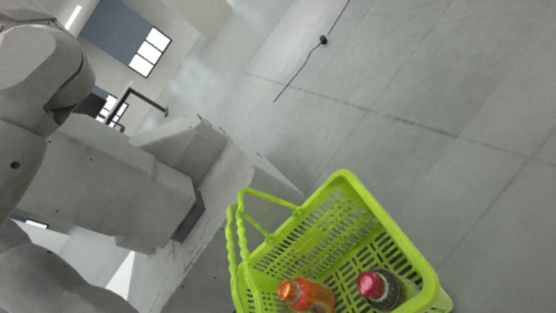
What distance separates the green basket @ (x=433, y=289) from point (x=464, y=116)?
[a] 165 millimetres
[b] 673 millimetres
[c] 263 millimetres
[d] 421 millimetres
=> d
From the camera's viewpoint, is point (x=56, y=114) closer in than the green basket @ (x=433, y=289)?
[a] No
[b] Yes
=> a
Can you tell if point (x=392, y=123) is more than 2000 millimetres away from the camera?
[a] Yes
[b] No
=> b
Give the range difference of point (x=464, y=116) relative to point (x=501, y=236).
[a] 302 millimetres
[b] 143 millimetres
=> b
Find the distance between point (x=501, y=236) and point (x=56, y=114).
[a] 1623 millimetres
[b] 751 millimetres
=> b
